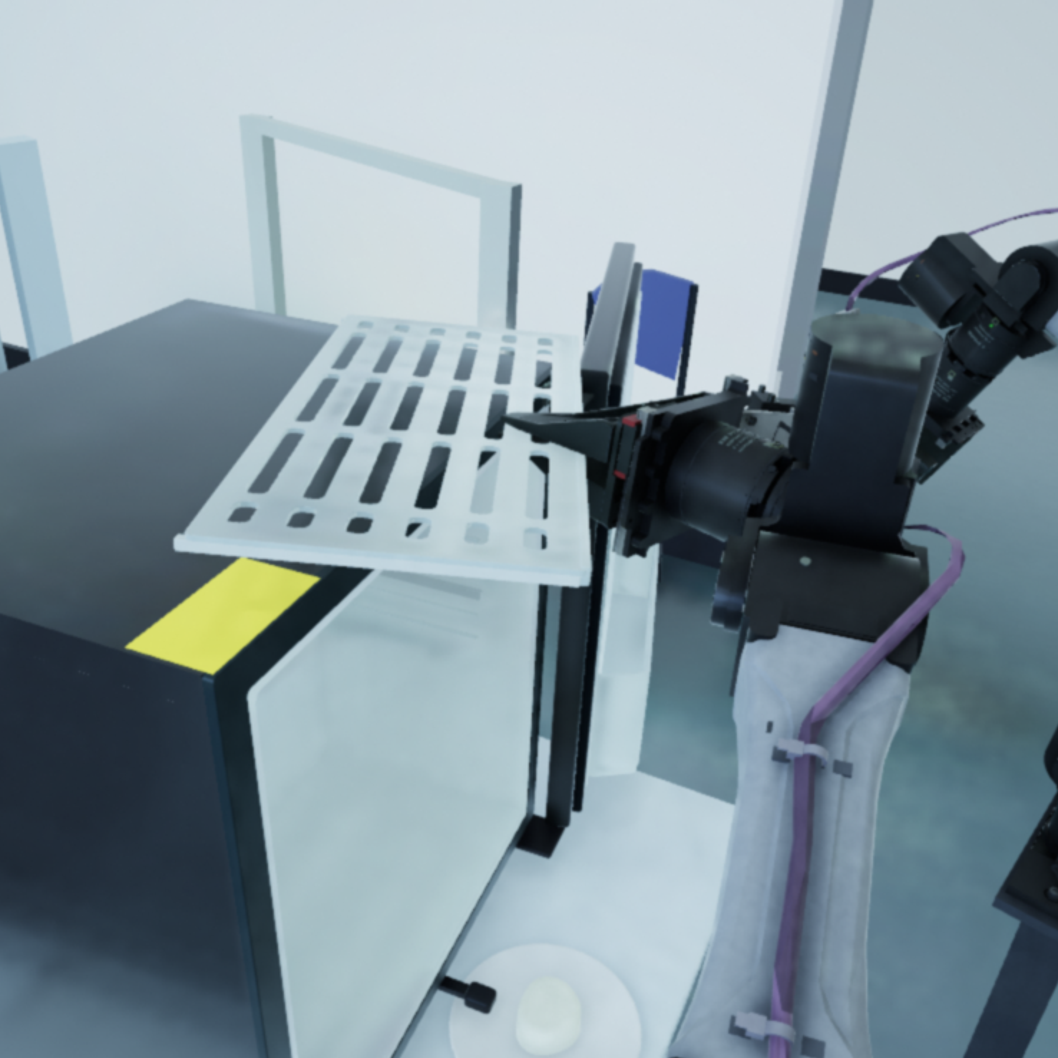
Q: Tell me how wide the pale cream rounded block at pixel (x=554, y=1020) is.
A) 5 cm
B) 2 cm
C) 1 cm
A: A) 5 cm
